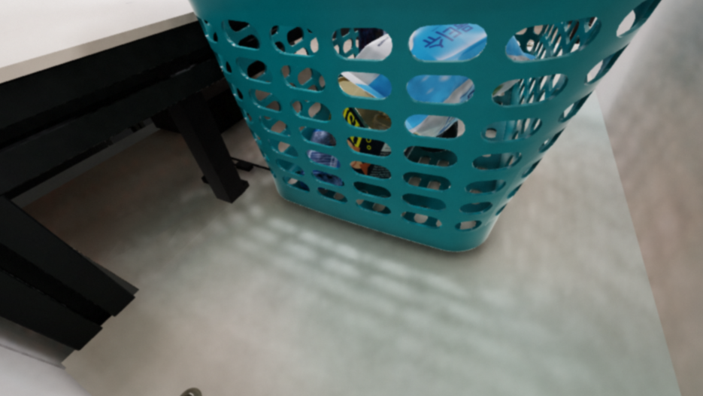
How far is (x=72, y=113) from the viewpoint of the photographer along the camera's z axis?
5.77 inches

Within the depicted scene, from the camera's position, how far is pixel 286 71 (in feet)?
1.683

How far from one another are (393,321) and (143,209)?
0.836ft

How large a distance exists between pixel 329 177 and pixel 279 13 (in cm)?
14.4

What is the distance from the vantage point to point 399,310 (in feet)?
0.576

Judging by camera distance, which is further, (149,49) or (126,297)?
(126,297)

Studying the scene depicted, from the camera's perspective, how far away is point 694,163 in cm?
17.5

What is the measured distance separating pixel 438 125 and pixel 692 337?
0.171 metres

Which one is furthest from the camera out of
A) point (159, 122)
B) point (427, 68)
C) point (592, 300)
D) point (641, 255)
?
point (159, 122)

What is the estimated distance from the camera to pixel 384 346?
0.527 feet

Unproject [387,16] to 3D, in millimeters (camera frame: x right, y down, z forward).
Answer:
(13, -67, 103)

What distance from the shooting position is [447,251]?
0.661 ft

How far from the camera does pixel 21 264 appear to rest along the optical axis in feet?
0.467

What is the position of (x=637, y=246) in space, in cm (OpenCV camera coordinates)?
(20.1, 3.4, 20.0)

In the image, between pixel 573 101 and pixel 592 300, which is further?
pixel 592 300

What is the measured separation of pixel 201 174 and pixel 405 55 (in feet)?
0.868

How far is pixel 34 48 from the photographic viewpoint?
0.439 feet
